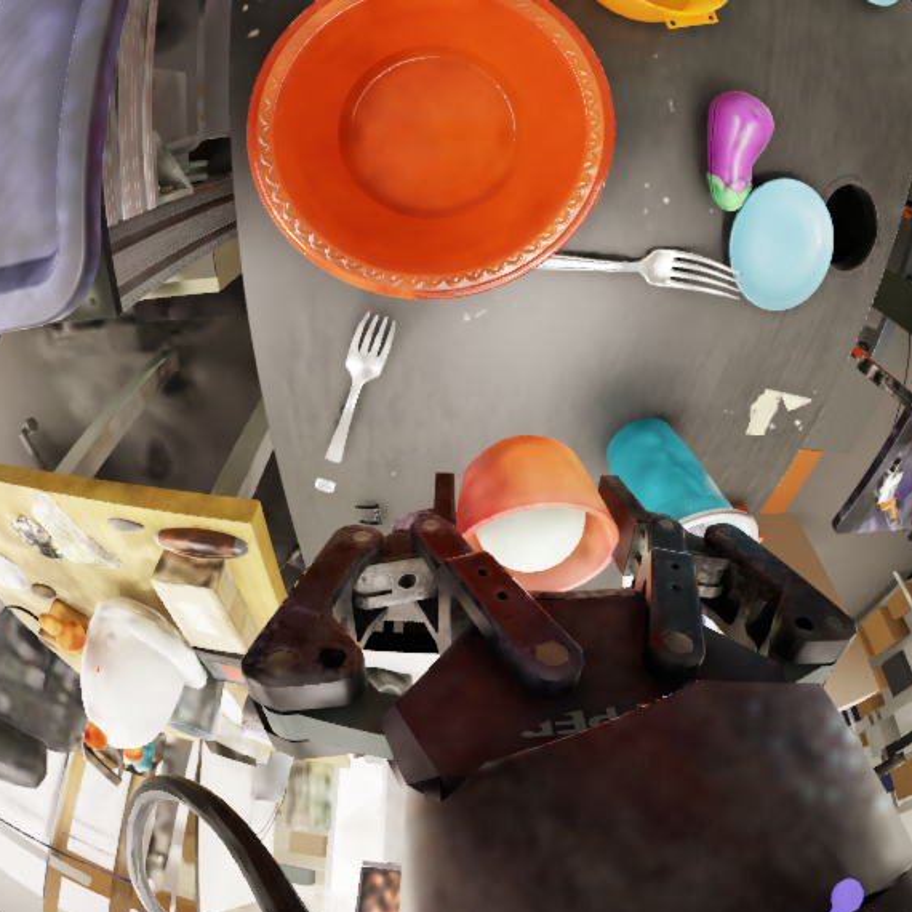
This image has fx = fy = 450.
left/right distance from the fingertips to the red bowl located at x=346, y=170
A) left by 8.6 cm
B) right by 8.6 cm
A
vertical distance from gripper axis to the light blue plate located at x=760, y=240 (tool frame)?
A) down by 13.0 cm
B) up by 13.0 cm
B
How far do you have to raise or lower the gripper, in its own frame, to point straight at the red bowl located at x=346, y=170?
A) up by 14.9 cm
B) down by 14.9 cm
A
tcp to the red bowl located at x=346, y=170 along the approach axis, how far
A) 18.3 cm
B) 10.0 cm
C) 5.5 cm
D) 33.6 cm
B
